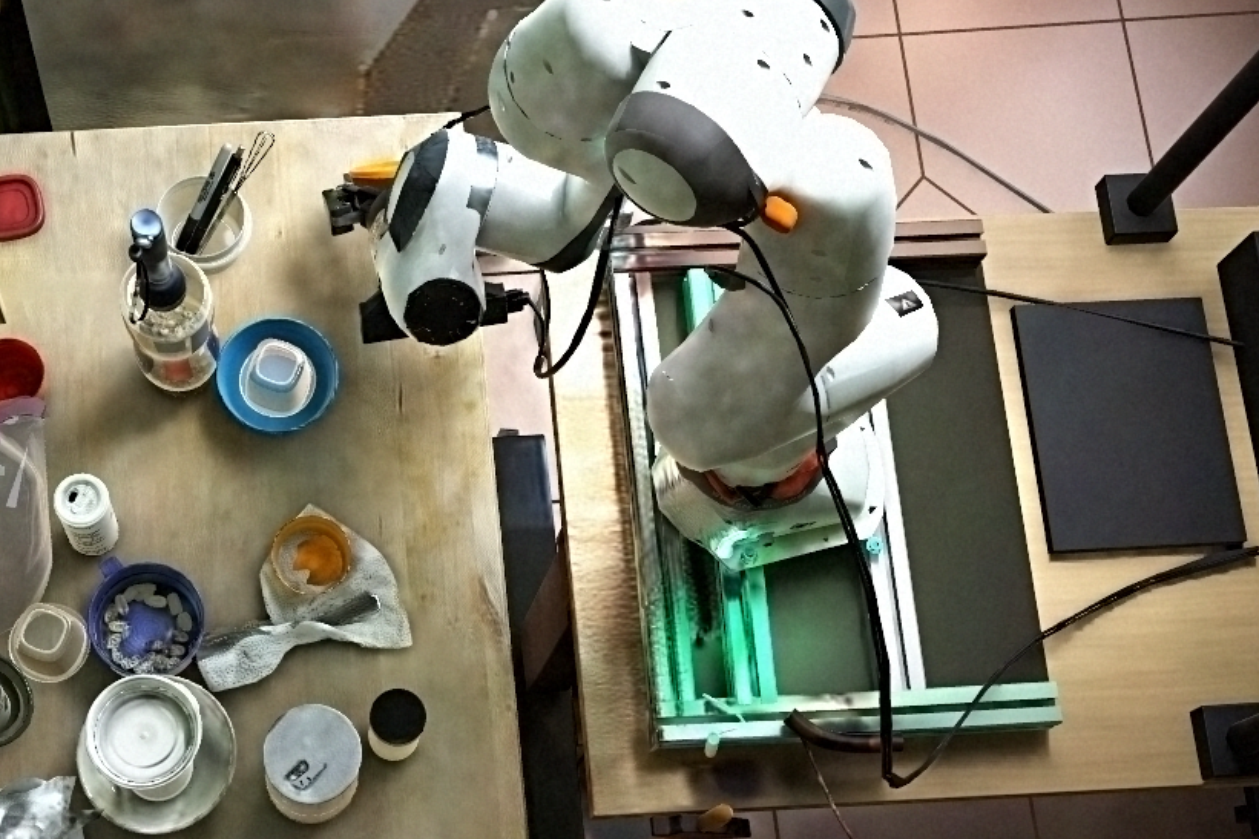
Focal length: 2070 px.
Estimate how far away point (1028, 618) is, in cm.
203.1
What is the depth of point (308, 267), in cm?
205.6
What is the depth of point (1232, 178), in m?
3.150
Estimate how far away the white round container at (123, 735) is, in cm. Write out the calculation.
Real span ≈ 9.6 cm
Opposite edges: (84, 732), (202, 732)
Span in the image = 202 - 84 = 118 px
Distance = focal length * real span / span in the image = 2070 * 9.6 / 118 = 168.4 cm
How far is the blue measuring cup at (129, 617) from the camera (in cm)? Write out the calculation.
Real span ≈ 10.8 cm
Opposite edges: (87, 611), (203, 630)
Span in the image = sqrt((203 - 87)^2 + (630 - 611)^2) = 118 px
Distance = focal length * real span / span in the image = 2070 * 10.8 / 118 = 189.5 cm
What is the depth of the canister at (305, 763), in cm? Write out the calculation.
Real span ≈ 8.2 cm
Opposite edges: (264, 763), (359, 763)
Span in the image = 359 - 264 = 95 px
Distance = focal length * real span / span in the image = 2070 * 8.2 / 95 = 178.7 cm
